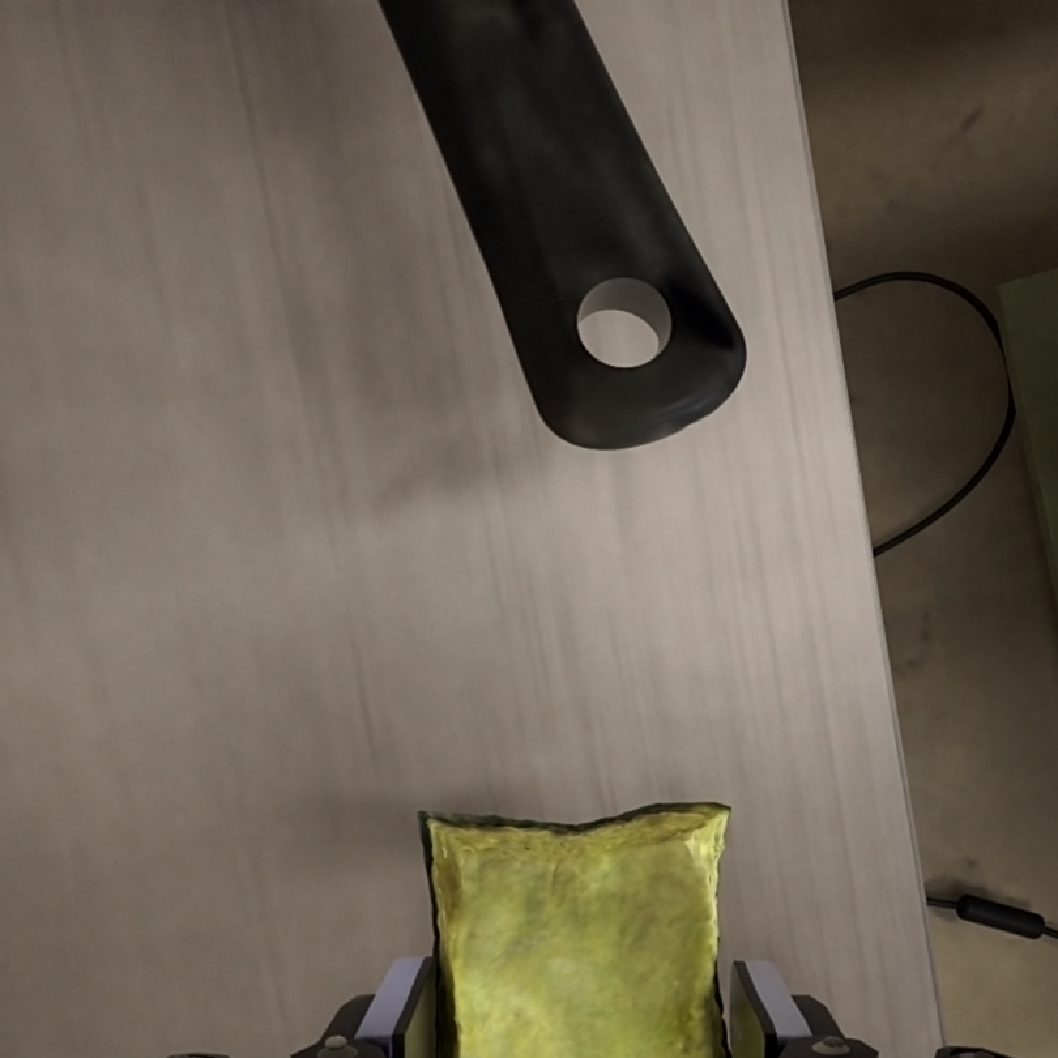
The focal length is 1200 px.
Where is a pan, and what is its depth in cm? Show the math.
Pixel: (545, 93)
Edges: (472, 238), (655, 167)
Size in the image = sqrt((655 - 472)^2 + (238 - 167)^2) = 196 px
Actual size ≈ 2.7 cm
Distance = focal length * actual size / size in the image = 1200 * 2.7 / 196 = 16.5 cm
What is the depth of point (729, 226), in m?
0.247
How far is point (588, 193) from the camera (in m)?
0.160
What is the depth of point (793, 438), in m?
0.251
